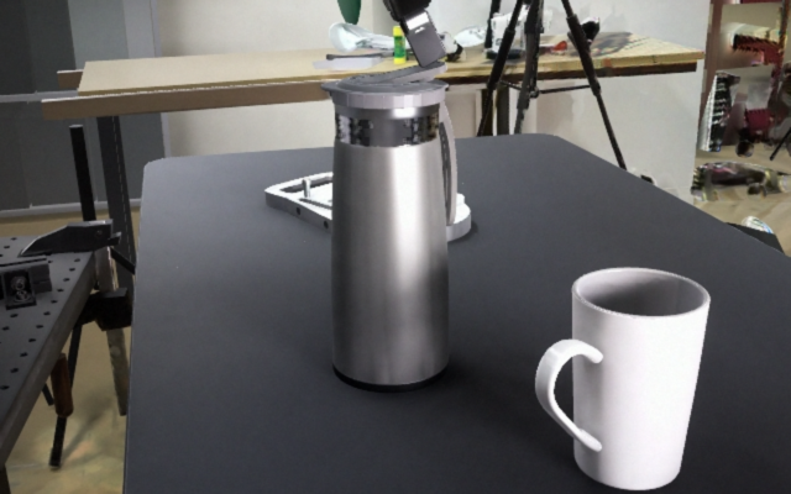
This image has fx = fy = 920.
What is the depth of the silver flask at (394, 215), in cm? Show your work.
Actual size ≈ 22.0 cm
Edges: (394, 108), (394, 392)
Size in pixels = 392 - 108 = 284 px
Depth = focal length × actual size / size in pixels = 920 × 22.0 / 284 = 71.3 cm
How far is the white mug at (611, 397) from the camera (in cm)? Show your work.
Actual size ≈ 14.3 cm
Edges: (596, 480), (637, 268)
Size in pixels = √((637 - 596)² + (480 - 268)²) = 216 px
Depth = focal length × actual size / size in pixels = 920 × 14.3 / 216 = 60.9 cm
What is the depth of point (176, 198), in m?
1.23
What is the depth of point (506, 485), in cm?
59.9
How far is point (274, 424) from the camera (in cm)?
67.6
